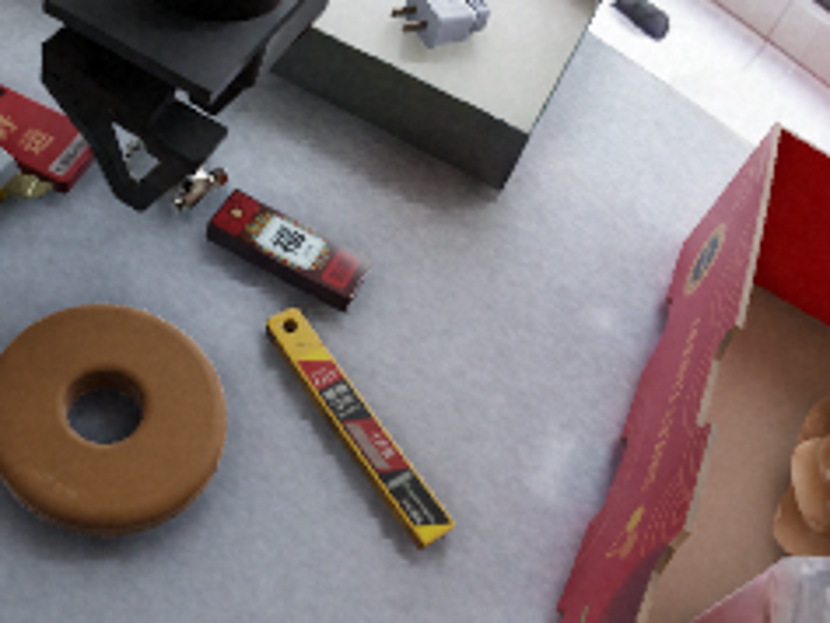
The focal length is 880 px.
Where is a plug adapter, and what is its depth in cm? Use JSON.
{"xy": [450, 22], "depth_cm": 46.4}
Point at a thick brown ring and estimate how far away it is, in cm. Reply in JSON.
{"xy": [75, 467], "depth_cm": 26.3}
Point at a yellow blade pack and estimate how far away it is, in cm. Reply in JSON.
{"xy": [397, 470], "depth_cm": 30.6}
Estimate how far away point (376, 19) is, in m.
0.483
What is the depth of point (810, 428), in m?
0.351
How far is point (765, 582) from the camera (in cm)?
24.3
